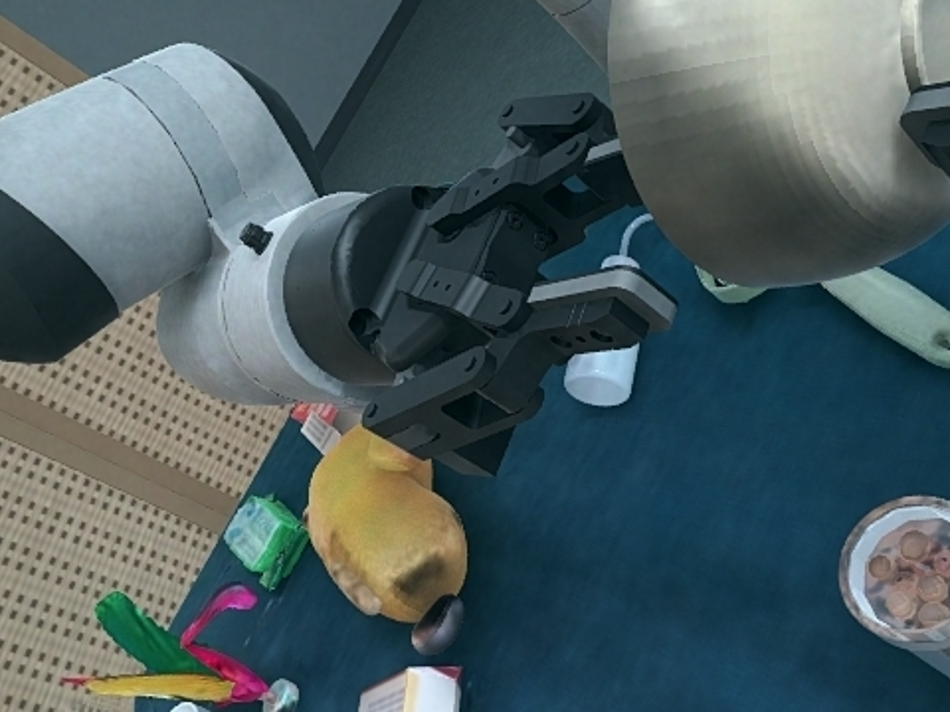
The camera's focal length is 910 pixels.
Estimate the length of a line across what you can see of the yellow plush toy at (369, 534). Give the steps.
Physical span ≈ 10.7 cm
Endpoints: (322, 557), (443, 499)
Span in the image = √((443 − 322)² + (557 − 499)²) = 134 px
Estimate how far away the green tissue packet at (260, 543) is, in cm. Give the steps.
Physical span ≈ 7.0 cm
Endpoints: (243, 561), (290, 514)
Span in the image = √((290 − 243)² + (561 − 514)²) = 66 px
Depth = focal length × physical span ÷ span in the image = 910 × 7.0 ÷ 66 = 96.5 cm
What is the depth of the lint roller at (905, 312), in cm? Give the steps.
Physical span ≈ 2.9 cm
Endpoints: (890, 335), (920, 290)
Span in the image = √((920 − 890)² + (335 − 290)²) = 54 px
Depth = focal length × physical span ÷ span in the image = 910 × 2.9 ÷ 54 = 48.9 cm
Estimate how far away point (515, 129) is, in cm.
32.0
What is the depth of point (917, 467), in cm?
46.9
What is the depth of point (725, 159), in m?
0.209
